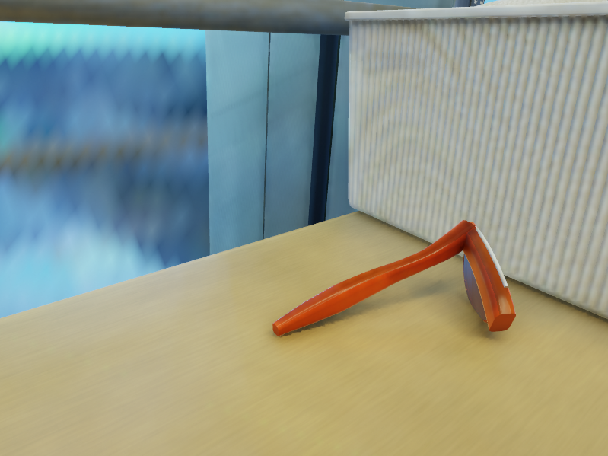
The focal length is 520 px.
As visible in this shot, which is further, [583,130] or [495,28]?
[495,28]

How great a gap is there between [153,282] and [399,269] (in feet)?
0.499

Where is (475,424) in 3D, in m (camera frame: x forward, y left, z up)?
(0.219, -0.072, -0.083)

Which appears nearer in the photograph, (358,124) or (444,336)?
(444,336)

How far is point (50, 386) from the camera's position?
0.219 meters

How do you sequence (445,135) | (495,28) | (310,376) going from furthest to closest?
(445,135) → (495,28) → (310,376)

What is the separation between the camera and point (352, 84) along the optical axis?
454 mm

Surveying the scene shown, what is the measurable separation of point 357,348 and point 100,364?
0.422 feet

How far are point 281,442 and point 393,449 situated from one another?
44mm

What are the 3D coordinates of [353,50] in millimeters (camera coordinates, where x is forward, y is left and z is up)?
(446, -39, 144)

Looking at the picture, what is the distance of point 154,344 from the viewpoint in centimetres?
25.7

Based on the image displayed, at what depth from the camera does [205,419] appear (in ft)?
0.682

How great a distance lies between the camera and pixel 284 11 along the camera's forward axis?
1.479ft

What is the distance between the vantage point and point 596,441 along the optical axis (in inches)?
8.50

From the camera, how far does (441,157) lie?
38.9 cm

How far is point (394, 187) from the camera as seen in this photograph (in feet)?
1.428

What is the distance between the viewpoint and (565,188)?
31.9cm

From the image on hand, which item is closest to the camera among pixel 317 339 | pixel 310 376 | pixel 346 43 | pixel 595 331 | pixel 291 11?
pixel 310 376

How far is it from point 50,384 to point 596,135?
1.004ft

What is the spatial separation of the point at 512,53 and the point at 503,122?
0.131ft

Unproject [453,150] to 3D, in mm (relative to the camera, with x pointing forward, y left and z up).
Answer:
(380, -104, 53)

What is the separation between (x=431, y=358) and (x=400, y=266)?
5.6 centimetres

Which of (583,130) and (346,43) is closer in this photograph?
(583,130)
